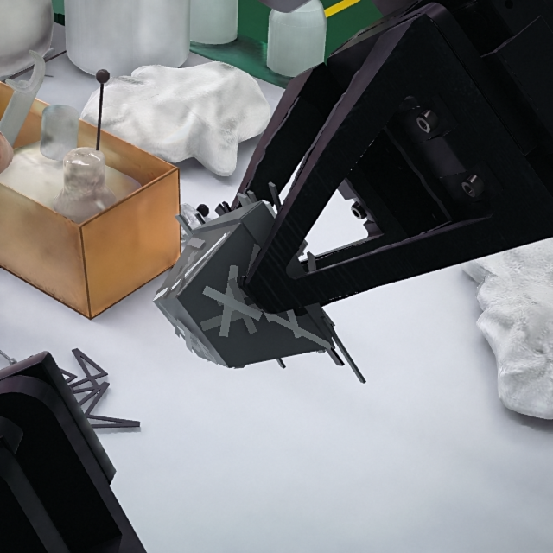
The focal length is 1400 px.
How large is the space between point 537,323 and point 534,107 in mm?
233

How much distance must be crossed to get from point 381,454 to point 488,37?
20.7 centimetres

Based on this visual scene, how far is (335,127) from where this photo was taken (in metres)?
0.359

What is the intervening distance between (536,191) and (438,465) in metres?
0.196

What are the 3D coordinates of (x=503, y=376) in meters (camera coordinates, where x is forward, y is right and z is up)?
(0.559, 0.090, -0.040)

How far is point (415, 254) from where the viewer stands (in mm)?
365

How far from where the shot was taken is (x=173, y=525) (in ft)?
1.639

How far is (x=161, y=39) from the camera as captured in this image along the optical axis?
76.6 cm

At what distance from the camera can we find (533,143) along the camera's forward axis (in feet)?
1.196

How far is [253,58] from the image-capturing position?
0.840 meters

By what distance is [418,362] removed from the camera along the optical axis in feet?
1.920

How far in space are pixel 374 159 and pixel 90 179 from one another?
19.3 centimetres

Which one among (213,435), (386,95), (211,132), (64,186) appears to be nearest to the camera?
(386,95)

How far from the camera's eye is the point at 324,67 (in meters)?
0.418

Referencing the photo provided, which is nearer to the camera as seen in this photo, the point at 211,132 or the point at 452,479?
the point at 452,479

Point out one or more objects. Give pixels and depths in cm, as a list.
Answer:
- small open box (92, 263): 58.9 cm

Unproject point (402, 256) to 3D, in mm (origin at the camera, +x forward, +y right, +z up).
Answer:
(365, 33, 5)

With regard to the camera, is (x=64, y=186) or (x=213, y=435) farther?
(x=64, y=186)
